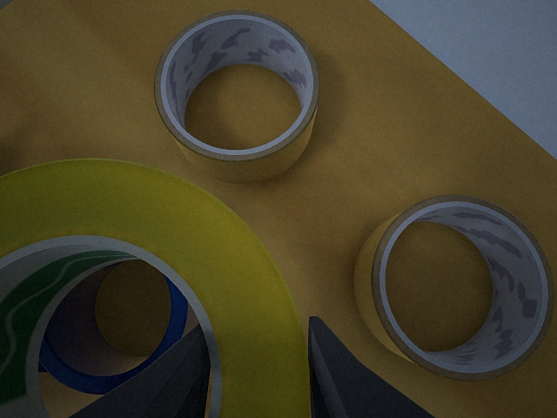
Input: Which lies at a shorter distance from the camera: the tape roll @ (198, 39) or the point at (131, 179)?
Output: Comparing the tape roll @ (198, 39) with the point at (131, 179), the nearer to the camera is the point at (131, 179).
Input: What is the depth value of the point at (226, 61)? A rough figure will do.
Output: Measured from the camera, the point at (226, 61) is 10 in away.
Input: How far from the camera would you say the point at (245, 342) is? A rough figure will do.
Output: The point at (245, 342) appears at a camera distance of 4 in.
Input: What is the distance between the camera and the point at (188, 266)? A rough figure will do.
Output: Measured from the camera, the point at (188, 266) is 4 in away.
